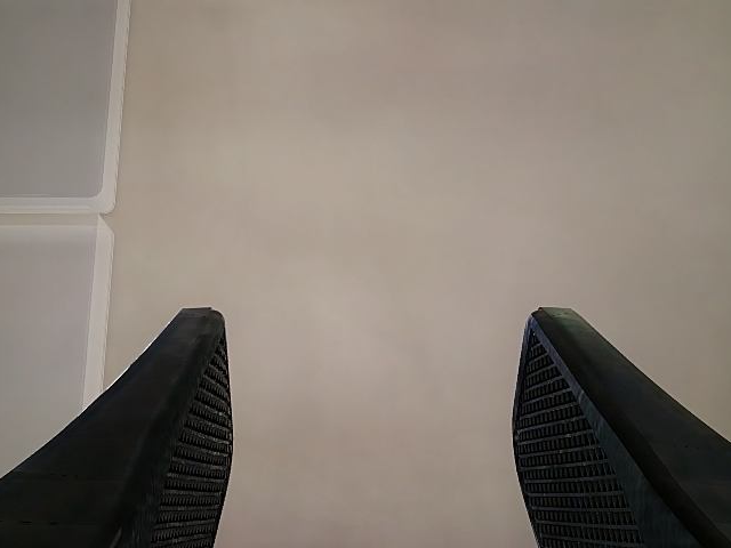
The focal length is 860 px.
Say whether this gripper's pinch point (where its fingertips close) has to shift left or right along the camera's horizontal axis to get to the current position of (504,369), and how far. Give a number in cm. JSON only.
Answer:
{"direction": "right", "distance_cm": 3.8}

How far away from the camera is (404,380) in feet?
0.809

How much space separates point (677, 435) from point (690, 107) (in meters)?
0.210

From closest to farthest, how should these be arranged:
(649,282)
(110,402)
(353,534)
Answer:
1. (110,402)
2. (353,534)
3. (649,282)

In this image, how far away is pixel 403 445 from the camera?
0.242 m

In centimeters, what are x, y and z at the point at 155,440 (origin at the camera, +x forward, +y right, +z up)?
(8.3, -2.0, -1.6)

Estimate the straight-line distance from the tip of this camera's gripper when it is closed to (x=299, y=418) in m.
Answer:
0.128

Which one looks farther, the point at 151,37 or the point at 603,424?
the point at 151,37

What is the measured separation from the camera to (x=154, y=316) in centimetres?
24.9

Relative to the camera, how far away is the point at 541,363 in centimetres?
10.8

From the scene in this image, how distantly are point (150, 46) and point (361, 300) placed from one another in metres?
0.107

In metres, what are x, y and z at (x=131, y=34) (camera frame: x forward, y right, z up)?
(0.273, -0.075, 0.077)

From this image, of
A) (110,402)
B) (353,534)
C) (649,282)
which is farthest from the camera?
(649,282)

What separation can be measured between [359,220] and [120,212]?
72mm

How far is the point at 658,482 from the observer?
77mm

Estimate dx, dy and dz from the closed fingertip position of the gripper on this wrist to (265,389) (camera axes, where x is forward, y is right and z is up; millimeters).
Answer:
(125, -30, -20)

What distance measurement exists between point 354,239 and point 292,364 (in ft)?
0.138

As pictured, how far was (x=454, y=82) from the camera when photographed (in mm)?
271

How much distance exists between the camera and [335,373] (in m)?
0.247

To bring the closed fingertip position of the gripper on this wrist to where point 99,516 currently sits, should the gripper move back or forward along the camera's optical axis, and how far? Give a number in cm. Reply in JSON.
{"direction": "back", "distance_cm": 5.1}

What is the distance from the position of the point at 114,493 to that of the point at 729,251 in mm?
229

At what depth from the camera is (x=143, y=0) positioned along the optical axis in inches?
10.86

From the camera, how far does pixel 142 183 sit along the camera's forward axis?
260 mm

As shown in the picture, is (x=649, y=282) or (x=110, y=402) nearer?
(x=110, y=402)

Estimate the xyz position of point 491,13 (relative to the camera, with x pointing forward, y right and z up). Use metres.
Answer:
(0.278, 0.041, 0.084)

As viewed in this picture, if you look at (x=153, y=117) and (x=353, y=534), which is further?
(x=153, y=117)

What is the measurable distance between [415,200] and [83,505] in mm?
198
